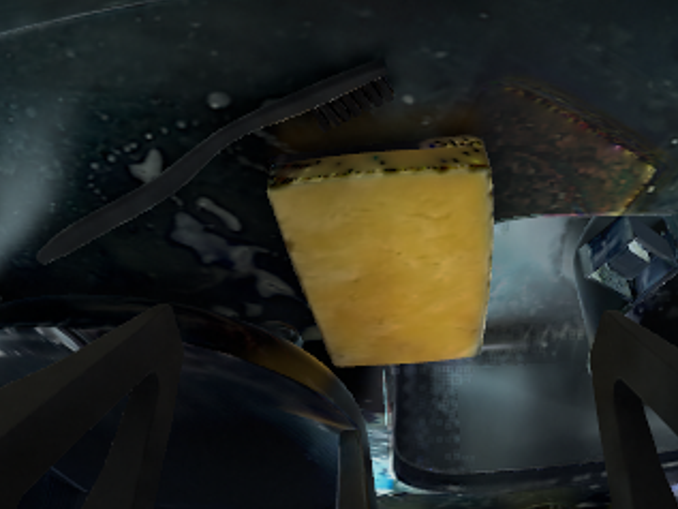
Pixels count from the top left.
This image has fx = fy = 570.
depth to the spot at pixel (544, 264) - 0.459 m
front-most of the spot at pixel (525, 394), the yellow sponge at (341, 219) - The yellow sponge at (341, 219)
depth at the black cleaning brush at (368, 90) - 0.174 m
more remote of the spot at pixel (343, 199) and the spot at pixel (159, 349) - The spot at pixel (343, 199)
